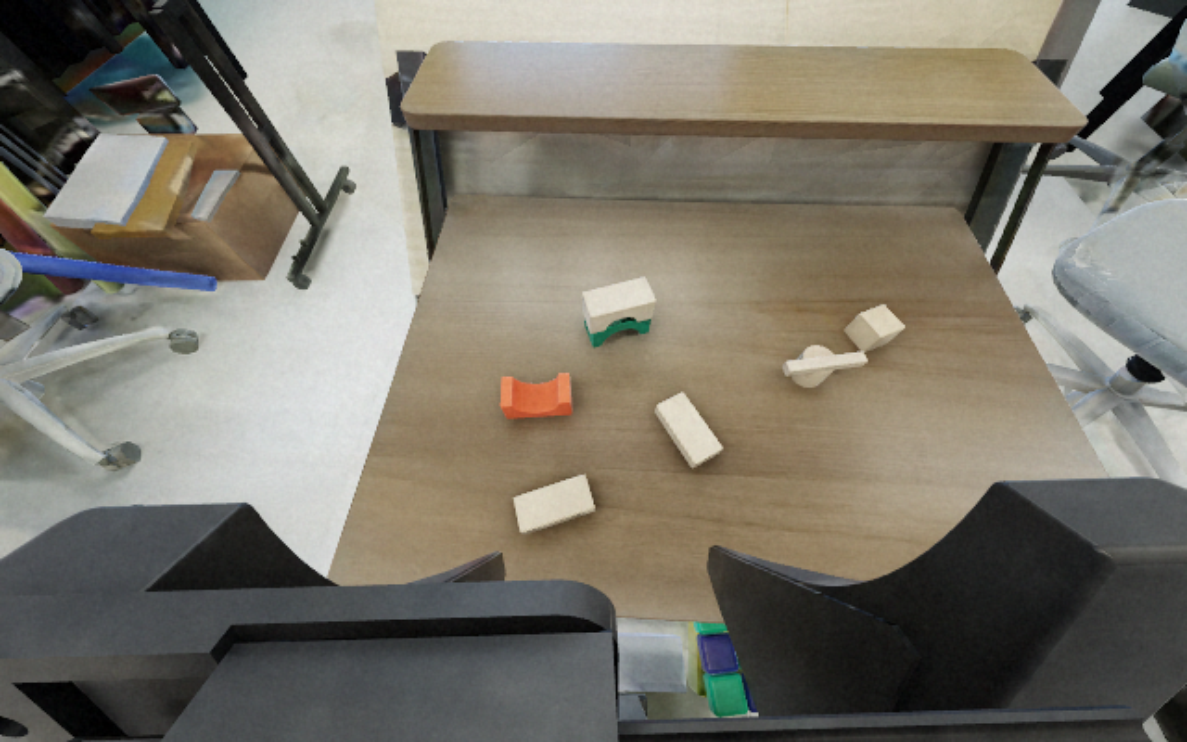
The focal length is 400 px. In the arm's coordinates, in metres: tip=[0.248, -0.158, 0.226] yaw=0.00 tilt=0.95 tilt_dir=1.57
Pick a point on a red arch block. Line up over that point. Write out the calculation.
Red arch block: at (551, 399)
Spot straight below the gripper: (602, 576)
Error right in the picture ~ -0.040 m
Error up in the picture ~ 0.141 m
Picture right, in the arm's axes = (cos(yaw), sin(yaw)) = (cos(0.00), sin(0.00)) = (1.000, 0.000)
Picture up, in the arm's axes = (-sin(yaw), cos(yaw)) = (0.000, 1.000)
Move = error right * picture right + error up * picture up = -0.040 * (1.000, 0.000) + 0.141 * (0.000, 1.000) = (-0.040, 0.141) m
Target = tip + move = (0.248, -0.158) + (-0.040, 0.141) = (0.208, -0.017) m
Length of the move = sqrt((-0.040)**2 + 0.141**2) = 0.147 m
Lined up before the move (within 0.02 m)? 0.147 >= 0.02, so no
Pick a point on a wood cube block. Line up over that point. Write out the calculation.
Wood cube block: at (878, 327)
Spot straight below the gripper: (602, 576)
Error right in the picture ~ 0.265 m
Error up in the picture ~ 0.200 m
Picture right, in the arm's axes = (cos(yaw), sin(yaw)) = (cos(0.00), sin(0.00)) = (1.000, 0.000)
Picture up, in the arm's axes = (-sin(yaw), cos(yaw)) = (0.000, 1.000)
Move = error right * picture right + error up * picture up = 0.265 * (1.000, 0.000) + 0.200 * (0.000, 1.000) = (0.265, 0.200) m
Target = tip + move = (0.248, -0.158) + (0.265, 0.200) = (0.513, 0.042) m
Length of the move = sqrt(0.265**2 + 0.200**2) = 0.332 m
Lined up before the move (within 0.02 m)? 0.332 >= 0.02, so no
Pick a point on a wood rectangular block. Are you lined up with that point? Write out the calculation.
Wood rectangular block: at (690, 438)
Spot straight below the gripper: (602, 576)
Error right in the picture ~ 0.079 m
Error up in the picture ~ 0.101 m
Picture right, in the arm's axes = (cos(yaw), sin(yaw)) = (cos(0.00), sin(0.00)) = (1.000, 0.000)
Picture up, in the arm's axes = (-sin(yaw), cos(yaw)) = (0.000, 1.000)
Move = error right * picture right + error up * picture up = 0.079 * (1.000, 0.000) + 0.101 * (0.000, 1.000) = (0.079, 0.101) m
Target = tip + move = (0.248, -0.158) + (0.079, 0.101) = (0.327, -0.057) m
Length of the move = sqrt(0.079**2 + 0.101**2) = 0.128 m
Lined up (within 0.02 m)? 0.128 >= 0.02, so no
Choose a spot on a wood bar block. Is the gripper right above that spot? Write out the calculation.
Wood bar block: at (794, 366)
Spot straight below the gripper: (602, 576)
Error right in the picture ~ 0.170 m
Error up in the picture ~ 0.154 m
Picture right, in the arm's axes = (cos(yaw), sin(yaw)) = (cos(0.00), sin(0.00)) = (1.000, 0.000)
Picture up, in the arm's axes = (-sin(yaw), cos(yaw)) = (0.000, 1.000)
Move = error right * picture right + error up * picture up = 0.170 * (1.000, 0.000) + 0.154 * (0.000, 1.000) = (0.170, 0.154) m
Target = tip + move = (0.248, -0.158) + (0.170, 0.154) = (0.418, -0.004) m
Length of the move = sqrt(0.170**2 + 0.154**2) = 0.229 m
Lined up (within 0.02 m)? 0.229 >= 0.02, so no
